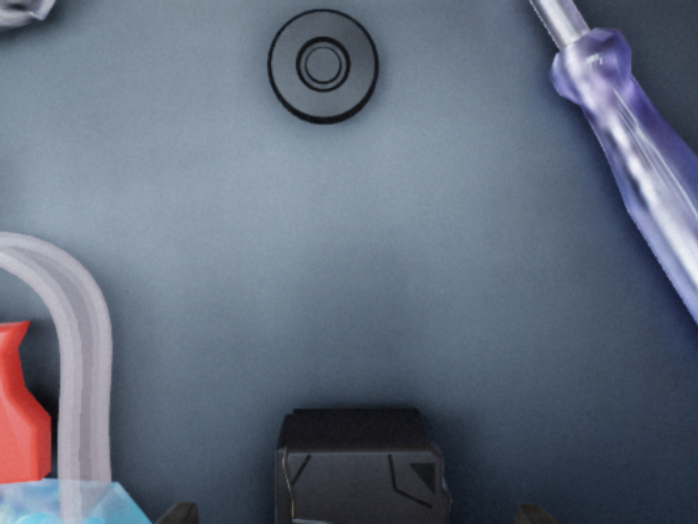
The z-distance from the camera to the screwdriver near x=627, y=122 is five inches.
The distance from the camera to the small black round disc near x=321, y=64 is five inches.
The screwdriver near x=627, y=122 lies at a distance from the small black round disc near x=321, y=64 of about two inches.
